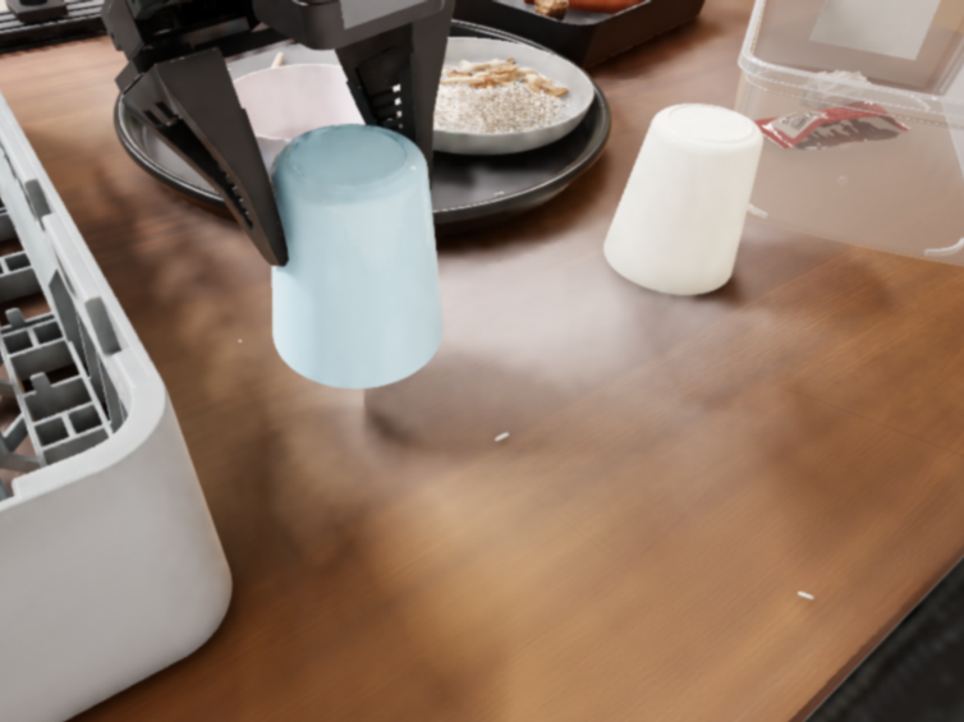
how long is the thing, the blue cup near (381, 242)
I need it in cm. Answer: 10.2 centimetres
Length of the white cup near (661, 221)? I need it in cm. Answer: 10.3 centimetres
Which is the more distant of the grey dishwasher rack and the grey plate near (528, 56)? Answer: the grey plate
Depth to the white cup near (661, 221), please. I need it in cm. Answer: 39.2 centimetres
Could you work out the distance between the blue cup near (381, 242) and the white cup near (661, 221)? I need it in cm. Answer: 19.9 centimetres
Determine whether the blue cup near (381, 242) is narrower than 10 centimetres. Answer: yes
